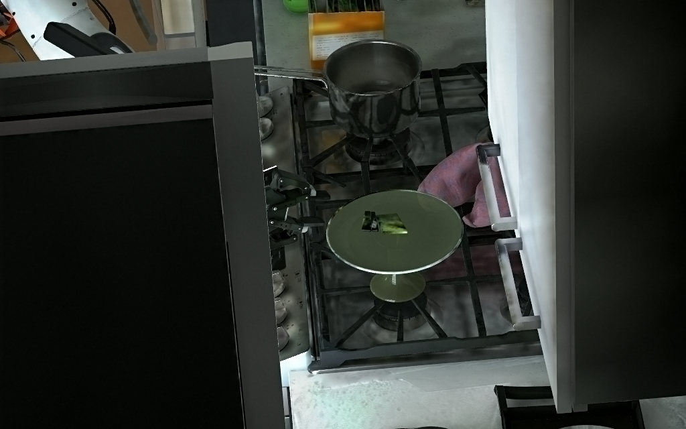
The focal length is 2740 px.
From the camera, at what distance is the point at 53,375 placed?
3.354m

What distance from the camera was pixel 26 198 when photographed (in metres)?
3.191

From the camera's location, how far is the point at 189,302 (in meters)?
3.301

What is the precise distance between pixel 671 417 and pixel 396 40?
1.164 m

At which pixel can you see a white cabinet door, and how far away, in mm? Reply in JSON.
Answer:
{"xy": [553, 17], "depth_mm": 3149}

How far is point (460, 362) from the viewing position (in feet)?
14.358

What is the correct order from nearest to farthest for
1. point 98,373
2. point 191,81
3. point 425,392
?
1. point 191,81
2. point 98,373
3. point 425,392

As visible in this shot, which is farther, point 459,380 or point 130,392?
point 459,380

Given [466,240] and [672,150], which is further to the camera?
[466,240]

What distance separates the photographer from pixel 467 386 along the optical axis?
4329 mm

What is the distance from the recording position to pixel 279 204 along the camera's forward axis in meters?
4.368

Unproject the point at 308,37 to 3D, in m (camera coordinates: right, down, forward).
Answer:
(-0.065, -0.332, 5.149)

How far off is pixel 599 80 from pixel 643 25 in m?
0.086

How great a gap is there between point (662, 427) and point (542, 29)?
113.8cm

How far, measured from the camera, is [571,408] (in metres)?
3.502

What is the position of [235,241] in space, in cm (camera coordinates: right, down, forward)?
(-12.9, 3.3, 328.5)

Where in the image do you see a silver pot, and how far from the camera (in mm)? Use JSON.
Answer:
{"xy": [386, 82], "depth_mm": 4904}

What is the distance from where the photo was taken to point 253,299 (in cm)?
334.0

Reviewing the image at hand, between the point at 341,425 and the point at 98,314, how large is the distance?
1034 mm

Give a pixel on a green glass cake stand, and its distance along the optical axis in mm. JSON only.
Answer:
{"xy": [433, 233], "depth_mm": 4405}
